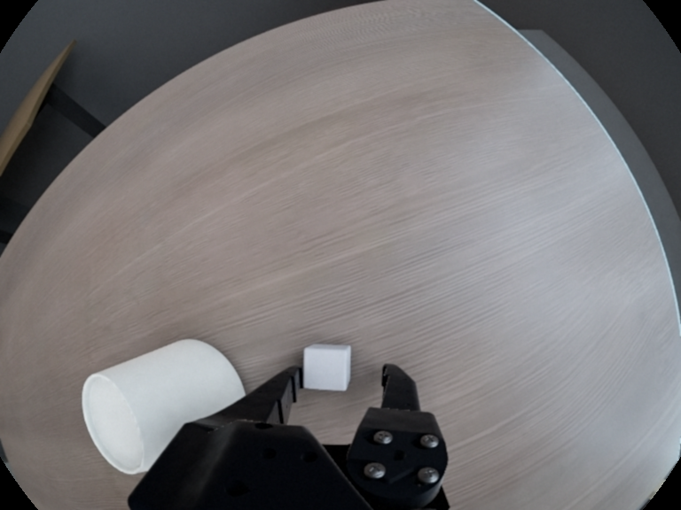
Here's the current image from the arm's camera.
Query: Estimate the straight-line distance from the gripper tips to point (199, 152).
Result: 17.8 cm
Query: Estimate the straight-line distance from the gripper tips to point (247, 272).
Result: 7.4 cm
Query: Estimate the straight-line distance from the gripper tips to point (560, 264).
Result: 14.5 cm
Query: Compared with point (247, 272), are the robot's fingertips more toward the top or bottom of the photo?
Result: bottom
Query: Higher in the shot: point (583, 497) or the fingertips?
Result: the fingertips
